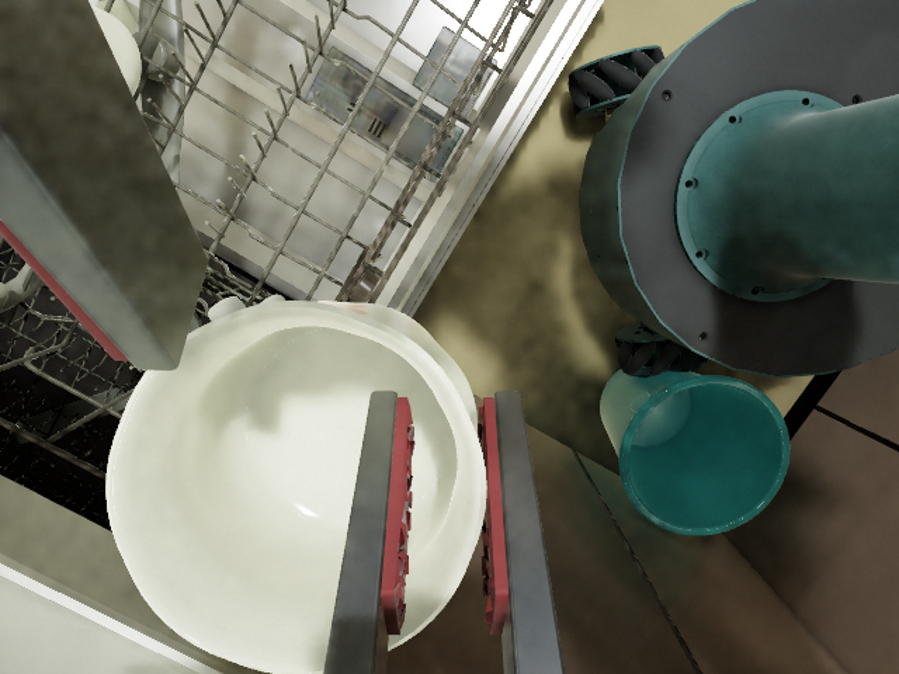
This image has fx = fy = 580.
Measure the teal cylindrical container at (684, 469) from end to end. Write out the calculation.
Physical size ~ 23.9 cm
Opposite edges: (615, 451), (789, 455)
Size in the image = sqrt((789 - 615)**2 + (455 - 451)**2) = 174 px
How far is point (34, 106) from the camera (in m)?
0.04
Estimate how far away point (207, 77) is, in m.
0.79
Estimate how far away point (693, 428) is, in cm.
100.6
